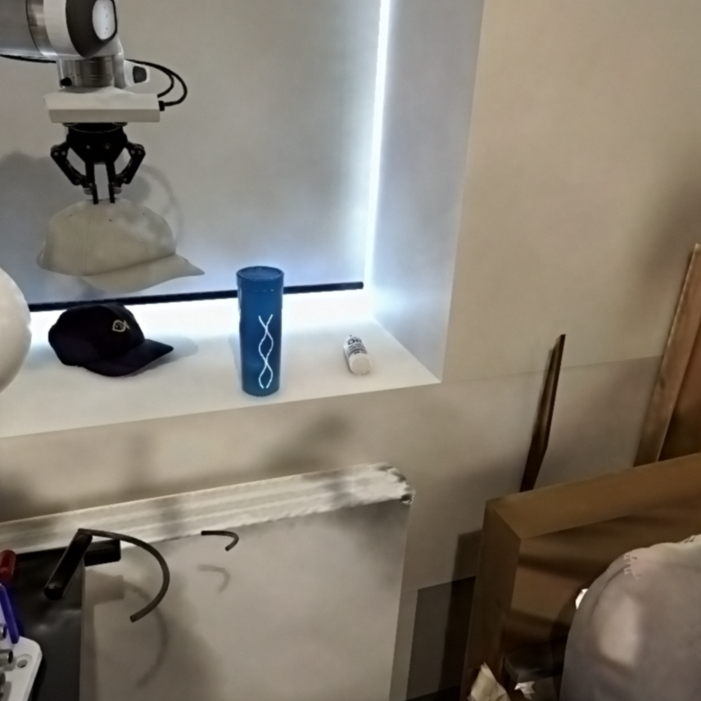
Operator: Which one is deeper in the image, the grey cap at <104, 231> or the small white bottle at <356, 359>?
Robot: The small white bottle.
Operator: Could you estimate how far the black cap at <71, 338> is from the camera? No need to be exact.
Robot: 47 inches.
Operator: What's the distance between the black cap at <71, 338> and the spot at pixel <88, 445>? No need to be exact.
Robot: 10 inches.
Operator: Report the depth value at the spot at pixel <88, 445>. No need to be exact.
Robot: 41 inches.
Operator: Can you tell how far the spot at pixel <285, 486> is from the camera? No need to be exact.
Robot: 46 inches.
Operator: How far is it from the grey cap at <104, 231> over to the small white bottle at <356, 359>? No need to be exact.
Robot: 20 inches.
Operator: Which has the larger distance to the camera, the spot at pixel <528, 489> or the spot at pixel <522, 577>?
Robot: The spot at pixel <528, 489>.
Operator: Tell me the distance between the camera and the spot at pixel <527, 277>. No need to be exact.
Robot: 47 inches.
